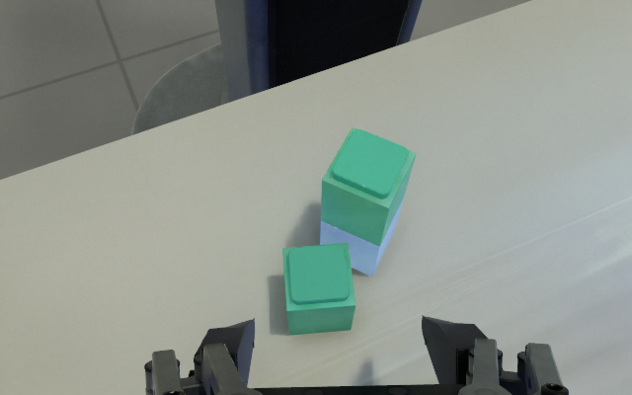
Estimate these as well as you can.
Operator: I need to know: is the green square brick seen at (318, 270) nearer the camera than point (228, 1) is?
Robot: yep
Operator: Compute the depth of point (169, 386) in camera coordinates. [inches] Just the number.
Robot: 5.0
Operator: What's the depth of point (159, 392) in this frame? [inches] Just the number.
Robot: 4.8
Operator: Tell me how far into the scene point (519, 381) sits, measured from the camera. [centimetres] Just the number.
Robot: 15.8
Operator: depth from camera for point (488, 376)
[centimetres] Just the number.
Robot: 12.9
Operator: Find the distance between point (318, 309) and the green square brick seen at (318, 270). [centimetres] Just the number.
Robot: 1.8
